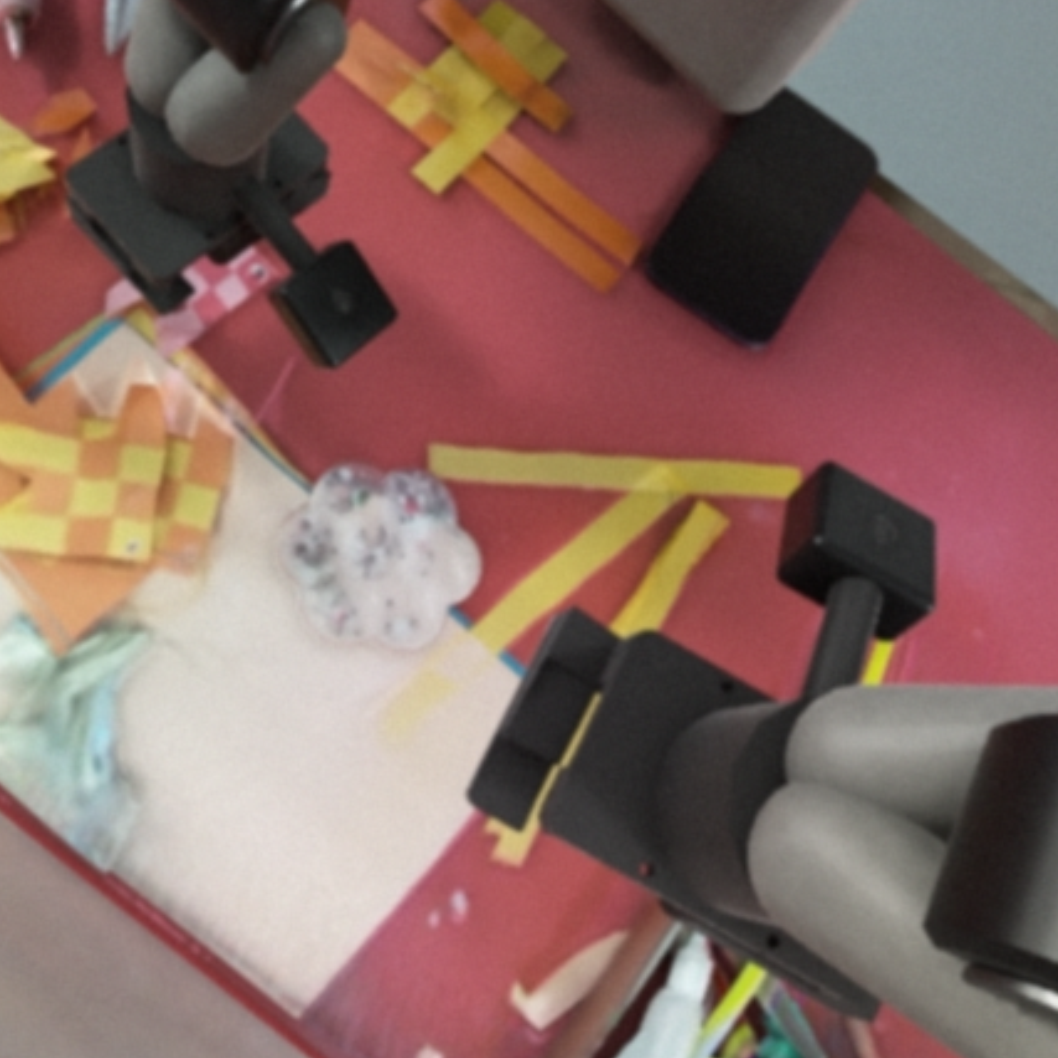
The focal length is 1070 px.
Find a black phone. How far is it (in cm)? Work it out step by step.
Pixel: (699, 261)
Edges: (699, 174), (824, 256)
Size in the image = √((824 - 699)² + (256 - 174)²) = 149 px
Physical size ≈ 8.8 cm
Distance from the camera = focal length × physical size / size in the image = 1070 × 8.8 / 149 = 63.2 cm
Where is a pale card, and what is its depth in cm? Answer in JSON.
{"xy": [286, 838], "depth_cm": 50.6}
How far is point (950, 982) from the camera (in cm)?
20.6
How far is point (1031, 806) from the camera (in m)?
0.200
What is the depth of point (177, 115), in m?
0.408
